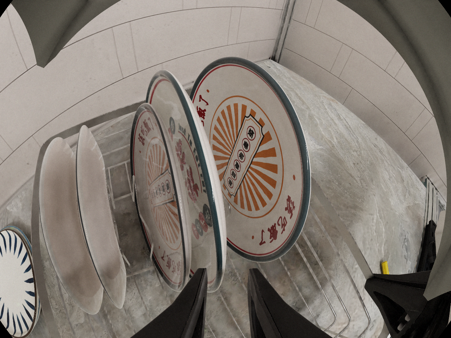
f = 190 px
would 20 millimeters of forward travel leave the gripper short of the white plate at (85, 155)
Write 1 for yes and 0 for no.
1
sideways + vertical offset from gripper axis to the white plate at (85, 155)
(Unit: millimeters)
left by 94 millimeters and up by 58 millimeters
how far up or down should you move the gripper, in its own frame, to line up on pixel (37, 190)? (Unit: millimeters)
up by 10 millimeters
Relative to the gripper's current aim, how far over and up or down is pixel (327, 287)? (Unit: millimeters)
right by 156 millimeters and down by 161 millimeters
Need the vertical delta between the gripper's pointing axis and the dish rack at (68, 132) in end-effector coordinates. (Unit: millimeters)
up by 66 millimeters
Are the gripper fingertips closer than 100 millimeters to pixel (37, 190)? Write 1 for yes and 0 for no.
0
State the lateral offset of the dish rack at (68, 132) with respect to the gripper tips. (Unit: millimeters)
left by 218 millimeters
